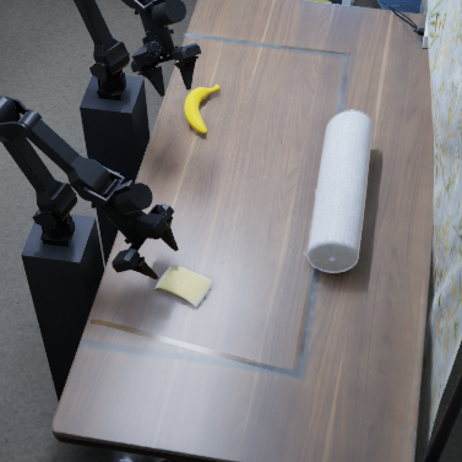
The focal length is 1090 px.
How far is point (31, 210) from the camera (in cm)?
375.4
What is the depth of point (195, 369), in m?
2.311
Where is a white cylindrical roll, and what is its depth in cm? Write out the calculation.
Location: (349, 131)
Endpoints: (316, 186), (366, 195)
Size in the image = √((366 − 316)² + (195 − 186)²) = 51 px
Real size ≈ 12.0 cm
Depth = focal length × real size ÷ size in the image = 1090 × 12.0 ÷ 51 = 256.5 cm
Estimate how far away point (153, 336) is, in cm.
236.7
